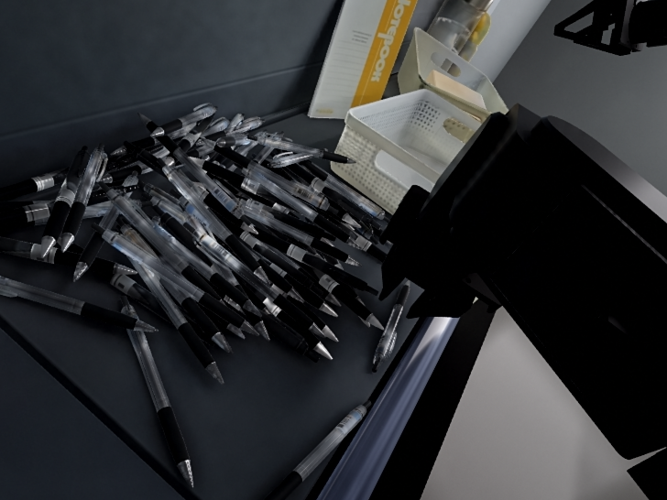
Looking at the black pen located at [355, 210] and the point at [494, 244], what sits nearer the lens is the point at [494, 244].
The point at [210, 308] has a depth from the camera of 35 centimeters.
The actual distance between the black pen located at [355, 210] and the clear pen located at [383, 343] is close to 14 centimeters.
The straight-line distance between the point at [345, 27] and the point at [403, 235] is 41 centimeters.
The camera is separated from the clear pen located at [383, 343] by 43 centimeters.
